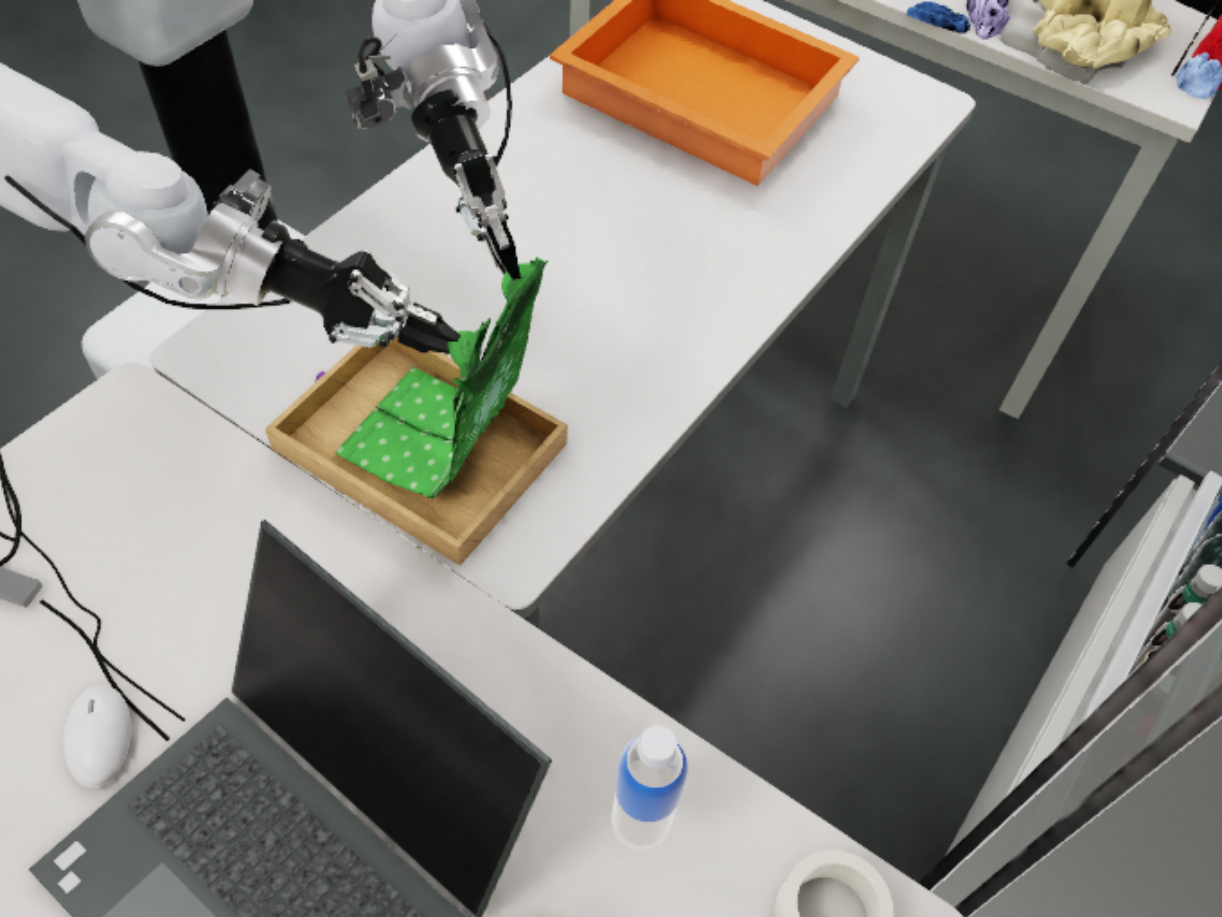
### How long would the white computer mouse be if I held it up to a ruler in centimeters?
10.3 cm, roughly.

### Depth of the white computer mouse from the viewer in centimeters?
The white computer mouse sits about 109.9 cm away.

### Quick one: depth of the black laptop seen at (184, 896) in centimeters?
About 104.6 cm from the camera.

